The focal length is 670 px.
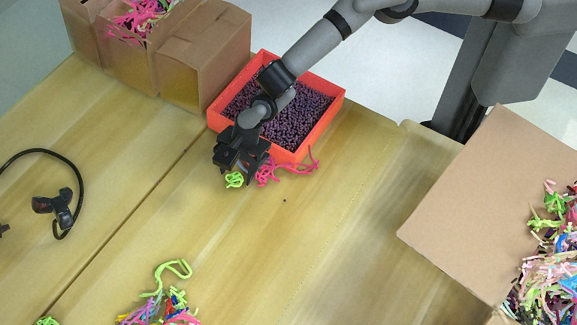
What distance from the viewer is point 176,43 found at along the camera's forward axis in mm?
1457

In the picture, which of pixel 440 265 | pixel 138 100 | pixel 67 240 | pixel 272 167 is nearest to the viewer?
pixel 440 265

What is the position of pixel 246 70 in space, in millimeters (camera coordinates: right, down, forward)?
(-99, -215, 1561)

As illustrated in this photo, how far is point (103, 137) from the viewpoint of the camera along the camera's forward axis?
1.499 meters

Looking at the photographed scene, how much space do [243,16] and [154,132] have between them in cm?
33.1

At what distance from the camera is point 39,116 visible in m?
1.518

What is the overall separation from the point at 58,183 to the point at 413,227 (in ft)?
2.469

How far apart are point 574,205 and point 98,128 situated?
100.6 centimetres

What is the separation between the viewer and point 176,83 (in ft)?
4.918

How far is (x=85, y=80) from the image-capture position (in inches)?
62.48

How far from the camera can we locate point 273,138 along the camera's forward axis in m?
1.510

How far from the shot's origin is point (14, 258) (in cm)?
131.9

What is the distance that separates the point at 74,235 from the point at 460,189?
0.769 metres

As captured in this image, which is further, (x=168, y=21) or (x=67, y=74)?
(x=67, y=74)

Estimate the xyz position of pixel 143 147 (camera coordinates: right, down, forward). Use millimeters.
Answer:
(-324, -34, 1491)

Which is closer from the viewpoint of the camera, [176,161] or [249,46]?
[176,161]

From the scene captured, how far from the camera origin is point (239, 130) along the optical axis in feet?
4.454
